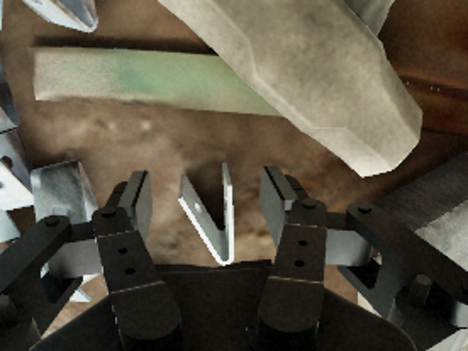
- If the gripper were to line up with the flat steel strip seen at (x=158, y=70), would it shift left or right?
- left
- For the fingers to point straight at the grey metal bracket seen at (x=221, y=250), how much horizontal and vertical travel is needed?
- 0.8 cm to the right / 3.6 cm down
- I need the offset from my fingertips to the surface at (x=70, y=204) along my own left/right, up/down and forward/back axes.
- 6.7 cm to the left / 1.2 cm down / 0.8 cm forward
- Q: Based on the wrist camera image, which vertical direction must the end effector shift to point directly at the flat steel strip seen at (x=158, y=70)?
- up
- What's the straight-line gap from fingertip to the surface at (x=75, y=190)?
- 6.5 cm
- What horizontal-and-vertical displacement aligns the gripper with the surface at (x=194, y=78)?
- 0.5 cm to the left / 4.7 cm up
